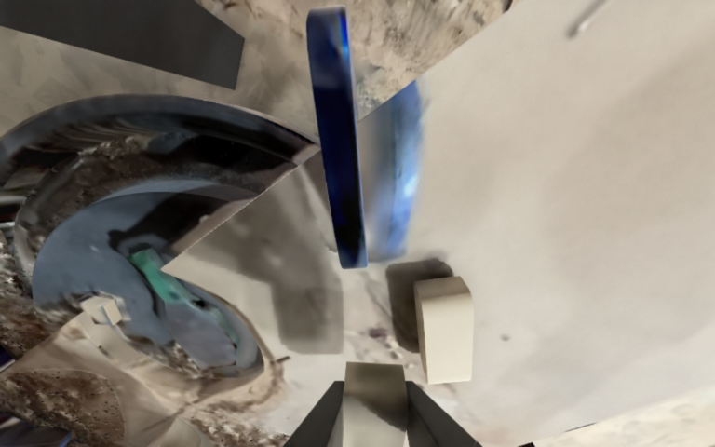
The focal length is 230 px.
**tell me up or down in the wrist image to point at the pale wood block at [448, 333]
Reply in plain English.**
Up.

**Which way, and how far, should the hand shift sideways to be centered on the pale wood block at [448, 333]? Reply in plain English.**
Should be 1.5 inches right.

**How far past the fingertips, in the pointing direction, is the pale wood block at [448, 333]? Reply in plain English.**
Around 0.7 inches to go.

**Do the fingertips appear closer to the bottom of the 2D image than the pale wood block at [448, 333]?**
Yes.

